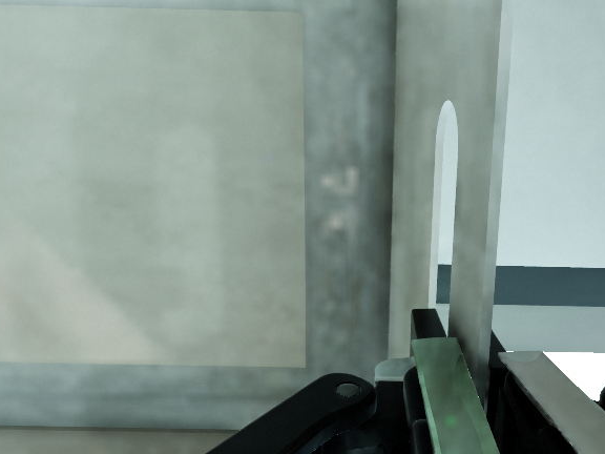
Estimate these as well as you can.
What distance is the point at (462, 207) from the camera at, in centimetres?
Approximately 14.6 centimetres.
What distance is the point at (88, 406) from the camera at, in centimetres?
Approximately 32.1 centimetres.
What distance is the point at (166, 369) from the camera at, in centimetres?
Approximately 30.2 centimetres.
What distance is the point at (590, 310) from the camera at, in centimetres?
Approximately 166.6 centimetres.
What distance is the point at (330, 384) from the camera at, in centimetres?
Approximately 11.8 centimetres.
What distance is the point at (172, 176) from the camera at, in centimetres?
Approximately 27.8 centimetres.
